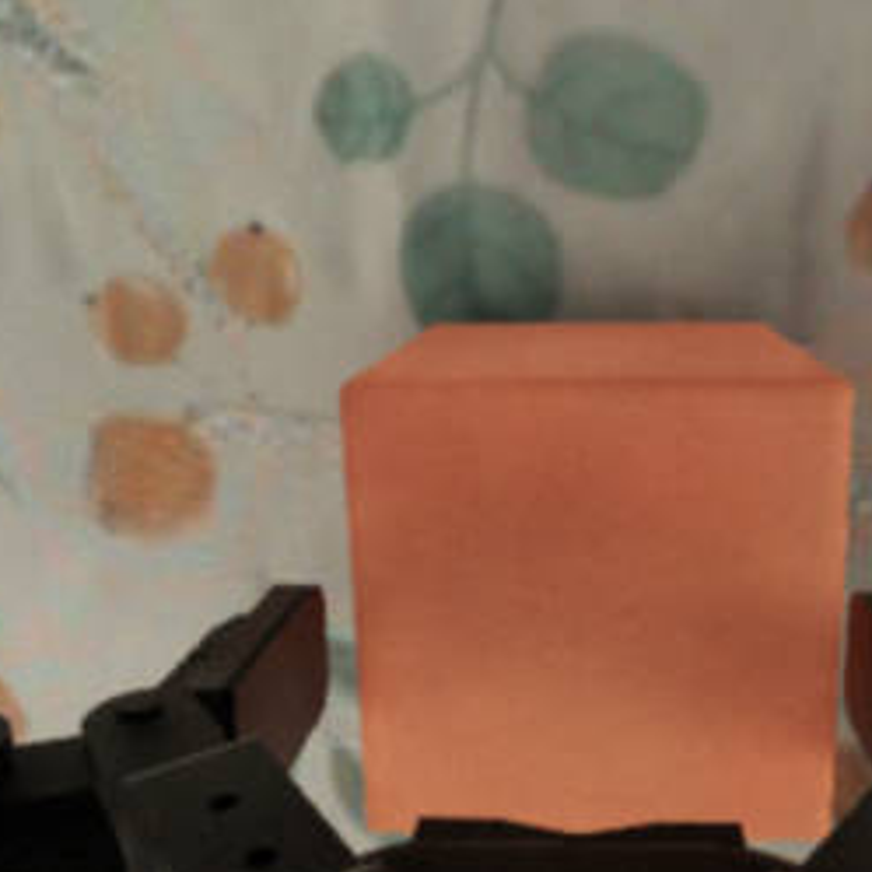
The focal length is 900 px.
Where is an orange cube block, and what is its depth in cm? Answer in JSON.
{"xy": [544, 499], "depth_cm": 12.5}
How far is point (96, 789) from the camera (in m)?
0.095
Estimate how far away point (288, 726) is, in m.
0.130
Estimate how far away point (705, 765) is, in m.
0.133
